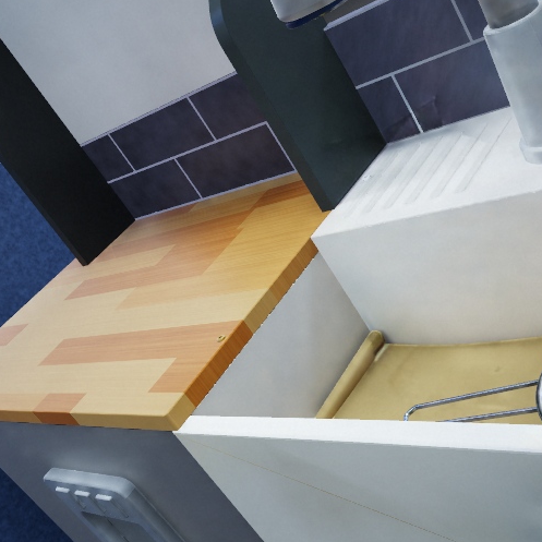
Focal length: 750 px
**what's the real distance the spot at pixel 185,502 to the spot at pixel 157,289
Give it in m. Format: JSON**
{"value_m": 0.168}

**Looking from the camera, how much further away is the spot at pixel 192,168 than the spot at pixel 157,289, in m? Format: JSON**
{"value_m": 0.118}

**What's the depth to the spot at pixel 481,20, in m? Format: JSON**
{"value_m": 0.461}

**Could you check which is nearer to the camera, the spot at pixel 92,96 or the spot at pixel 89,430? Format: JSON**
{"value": "spot at pixel 89,430"}

